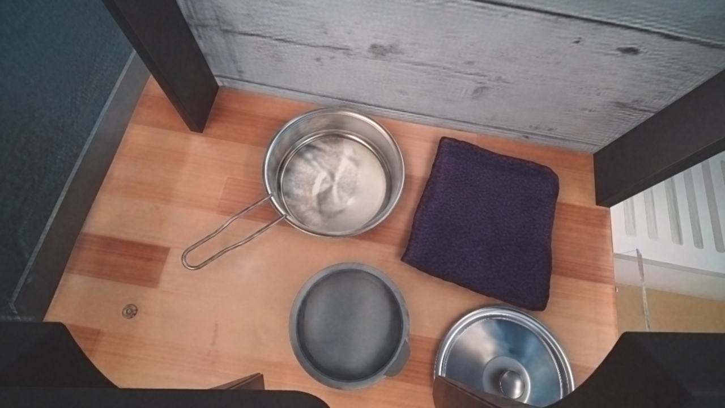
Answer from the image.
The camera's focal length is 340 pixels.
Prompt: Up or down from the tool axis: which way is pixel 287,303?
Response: To aim directly at pixel 287,303, the end effector must shift, in its own frame, down.

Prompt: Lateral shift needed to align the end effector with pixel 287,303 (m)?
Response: The left/right gap between the gripper fingers and pixel 287,303 measures 0.045 metres to the left.

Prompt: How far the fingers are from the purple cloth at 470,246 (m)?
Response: The purple cloth lies roughly 0.138 metres from the fingertips.

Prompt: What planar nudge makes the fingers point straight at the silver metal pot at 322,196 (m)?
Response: Aligning the claw with the silver metal pot at 322,196 in the end effector's frame takes 0.023 metres to the left and 0.033 metres up.

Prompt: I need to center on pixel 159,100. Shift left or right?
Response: With respect to the fingers, pixel 159,100 is located on the left.

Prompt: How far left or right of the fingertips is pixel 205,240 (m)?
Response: Centering the tool tip on pixel 205,240 calls for a sideways translation of 0.092 metres to the left.

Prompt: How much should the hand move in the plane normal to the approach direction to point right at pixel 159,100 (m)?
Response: To center pixel 159,100 on the tool axis, the gripper moves 0.157 metres to the left and 0.098 metres up.

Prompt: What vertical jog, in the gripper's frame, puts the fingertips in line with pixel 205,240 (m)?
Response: In the gripper's frame, pixel 205,240's up/down displacement from the approach line is 0.024 metres up.

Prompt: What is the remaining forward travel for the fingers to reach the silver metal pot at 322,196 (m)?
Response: Along where the gripper points, the separation between its tips and the silver metal pot at 322,196 is 0.137 metres.

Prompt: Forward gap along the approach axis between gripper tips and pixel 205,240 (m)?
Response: In the pointing direction, the distance still to close between the jaws and pixel 205,240 is 0.084 metres.

